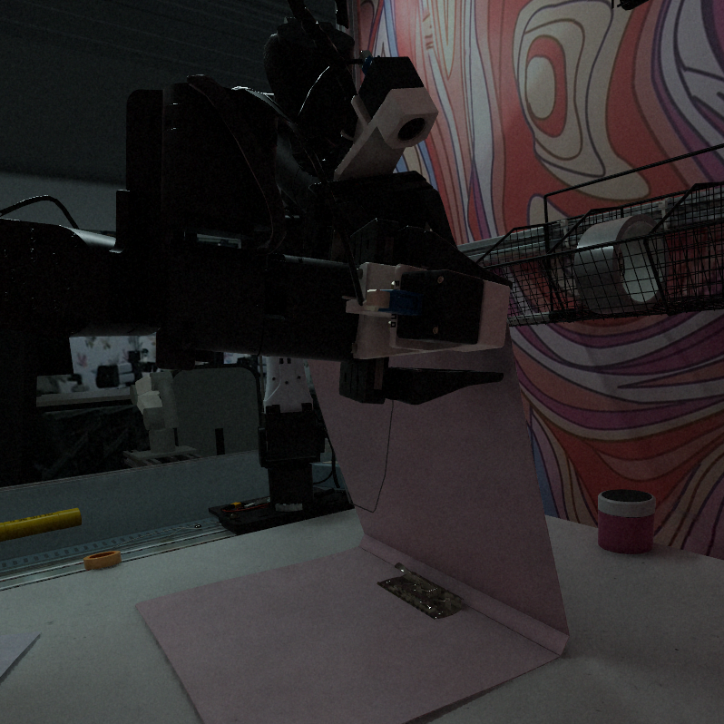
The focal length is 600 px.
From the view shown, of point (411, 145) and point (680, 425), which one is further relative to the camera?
point (680, 425)

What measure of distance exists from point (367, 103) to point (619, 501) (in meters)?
0.458

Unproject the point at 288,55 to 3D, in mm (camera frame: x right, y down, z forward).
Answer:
(-50, -214, 470)

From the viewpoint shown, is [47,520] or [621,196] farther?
[47,520]

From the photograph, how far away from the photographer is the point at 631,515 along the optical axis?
0.606m

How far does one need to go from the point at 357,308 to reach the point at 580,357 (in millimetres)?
587

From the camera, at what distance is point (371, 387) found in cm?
33.7

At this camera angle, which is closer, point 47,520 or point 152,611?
point 152,611

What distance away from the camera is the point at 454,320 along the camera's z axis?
0.858ft

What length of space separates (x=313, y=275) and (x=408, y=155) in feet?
2.702

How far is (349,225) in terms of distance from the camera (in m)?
0.452

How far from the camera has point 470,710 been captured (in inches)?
14.03

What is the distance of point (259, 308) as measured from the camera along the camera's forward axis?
1.065 feet

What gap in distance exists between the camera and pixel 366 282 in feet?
1.079

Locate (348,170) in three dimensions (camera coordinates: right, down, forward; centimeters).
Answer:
(-0.7, -13.4, 45.9)

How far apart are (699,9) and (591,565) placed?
59.3 cm

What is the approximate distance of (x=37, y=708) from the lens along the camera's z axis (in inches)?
15.63

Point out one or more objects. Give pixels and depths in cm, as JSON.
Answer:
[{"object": "yellow tube", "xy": [73, 515], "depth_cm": 83.4}, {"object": "short pink cylinder", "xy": [621, 507], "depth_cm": 61.0}]
